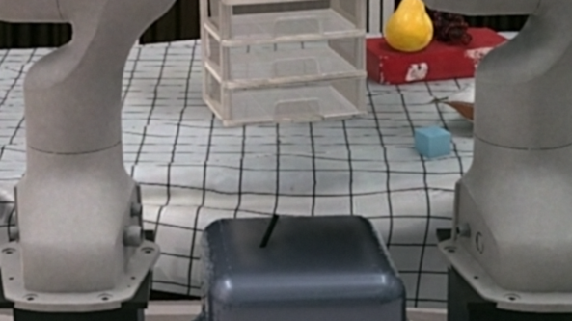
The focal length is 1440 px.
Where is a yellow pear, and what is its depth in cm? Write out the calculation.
Location: (412, 21)
Edge pixels: (396, 48), (424, 8)
Apparent span = √((424 − 396)² + (48 − 8)²) = 49 px
Real span ≈ 7.8 cm
Distance from the camera = focal length × real span / apparent span = 1440 × 7.8 / 49 = 229.2 cm
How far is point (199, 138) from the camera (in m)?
2.06
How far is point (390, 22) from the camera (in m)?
2.30
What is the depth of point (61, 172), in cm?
158.6
